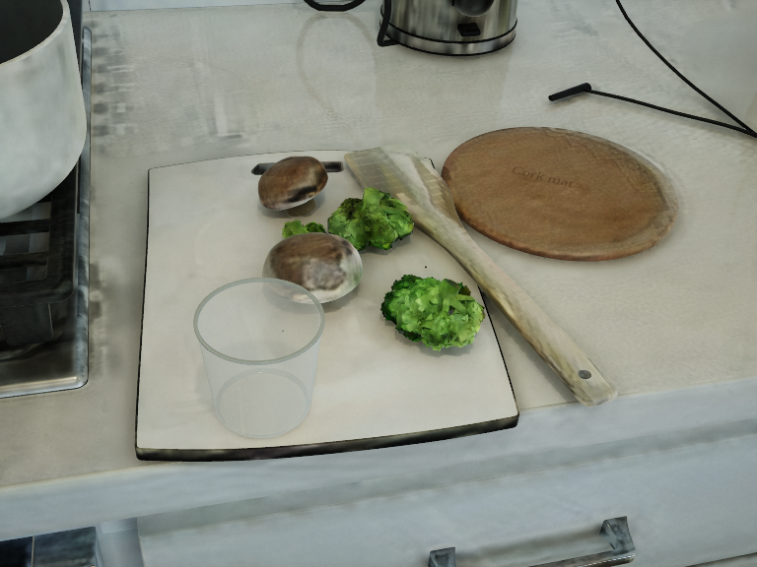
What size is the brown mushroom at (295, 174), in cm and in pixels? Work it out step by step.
Real size: about 4.5 cm
Edges: (279, 210), (305, 155)
Size in pixels = sqrt((305 - 279)^2 + (210 - 155)^2) = 61 px
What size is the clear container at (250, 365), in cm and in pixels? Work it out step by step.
Real size: about 8.6 cm
Edges: (248, 278), (287, 431)
Size in pixels = sqrt((287 - 248)^2 + (431 - 278)^2) = 158 px
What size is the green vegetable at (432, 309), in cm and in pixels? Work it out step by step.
Real size: about 6.2 cm
Edges: (390, 291), (478, 329)
Size in pixels = sqrt((478 - 390)^2 + (329 - 291)^2) = 96 px
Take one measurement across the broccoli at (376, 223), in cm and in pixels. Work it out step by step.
Real size: about 5.3 cm
Edges: (341, 202), (403, 239)
Size in pixels = sqrt((403 - 341)^2 + (239 - 202)^2) = 72 px
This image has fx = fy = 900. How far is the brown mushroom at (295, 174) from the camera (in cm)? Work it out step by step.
Distance = focal length * real size / size in pixels = 900 * 4.5 / 61 = 66.4 cm
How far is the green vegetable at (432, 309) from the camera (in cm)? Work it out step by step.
Distance = focal length * real size / size in pixels = 900 * 6.2 / 96 = 58.1 cm
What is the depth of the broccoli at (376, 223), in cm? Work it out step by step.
Distance = focal length * real size / size in pixels = 900 * 5.3 / 72 = 66.2 cm
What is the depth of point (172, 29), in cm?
92.6
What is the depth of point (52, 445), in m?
0.49
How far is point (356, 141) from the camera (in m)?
0.77
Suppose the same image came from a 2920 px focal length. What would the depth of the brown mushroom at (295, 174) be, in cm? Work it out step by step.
Distance = focal length * real size / size in pixels = 2920 * 4.5 / 61 = 215.4 cm
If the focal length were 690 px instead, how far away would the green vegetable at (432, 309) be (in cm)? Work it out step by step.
Distance = focal length * real size / size in pixels = 690 * 6.2 / 96 = 44.6 cm
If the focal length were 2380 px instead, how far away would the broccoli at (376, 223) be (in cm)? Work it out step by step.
Distance = focal length * real size / size in pixels = 2380 * 5.3 / 72 = 175.2 cm
